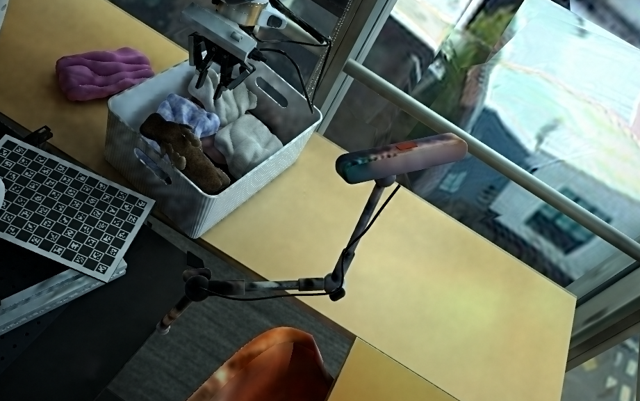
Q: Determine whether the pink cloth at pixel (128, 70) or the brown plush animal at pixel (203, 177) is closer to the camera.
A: the brown plush animal
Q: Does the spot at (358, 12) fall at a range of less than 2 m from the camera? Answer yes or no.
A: yes
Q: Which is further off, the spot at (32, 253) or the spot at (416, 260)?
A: the spot at (416, 260)
